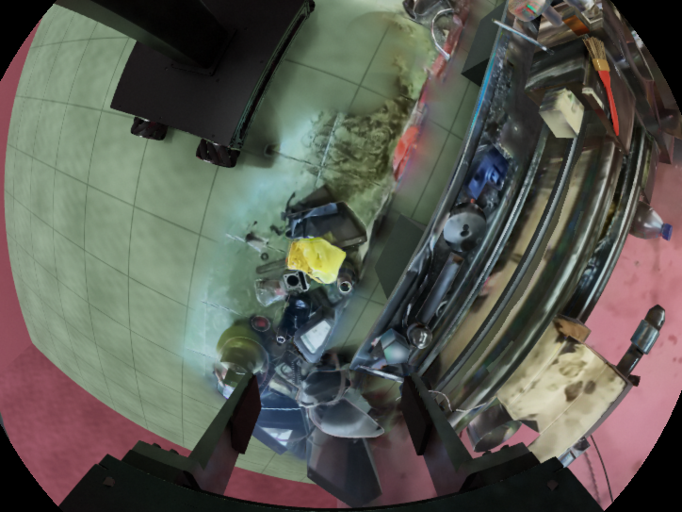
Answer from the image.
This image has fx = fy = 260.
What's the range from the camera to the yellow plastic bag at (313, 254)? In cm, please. 95.2
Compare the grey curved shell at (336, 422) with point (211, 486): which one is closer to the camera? point (211, 486)
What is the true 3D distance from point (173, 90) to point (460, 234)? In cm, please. 89.5
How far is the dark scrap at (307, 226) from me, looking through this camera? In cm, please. 94.1
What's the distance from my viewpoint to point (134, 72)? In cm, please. 51.5
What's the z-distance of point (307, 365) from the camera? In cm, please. 116.3
